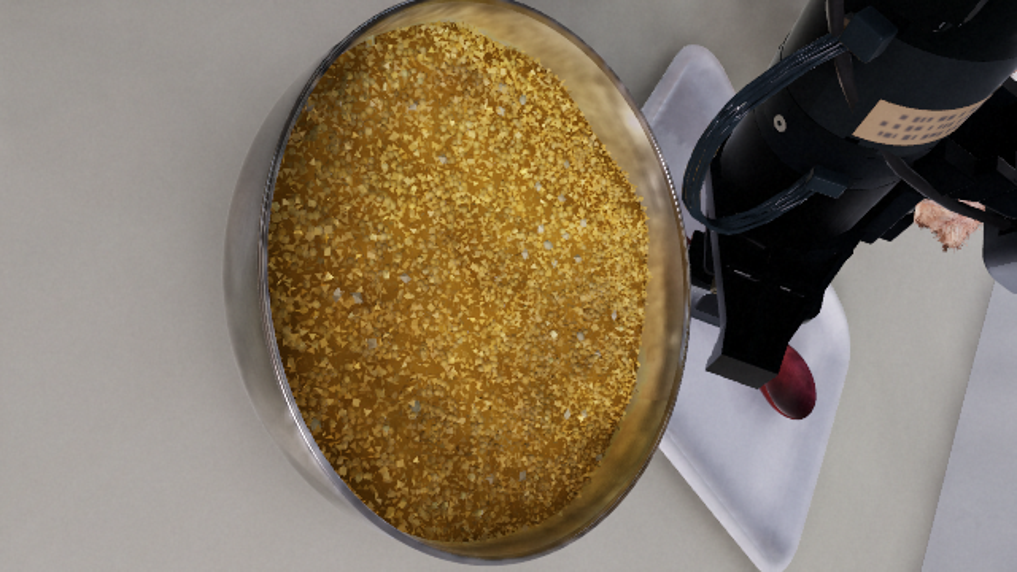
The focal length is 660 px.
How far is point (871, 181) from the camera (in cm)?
20.9
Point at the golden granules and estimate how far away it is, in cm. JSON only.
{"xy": [402, 378], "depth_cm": 16.4}
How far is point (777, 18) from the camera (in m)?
0.448
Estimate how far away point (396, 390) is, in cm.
16.3
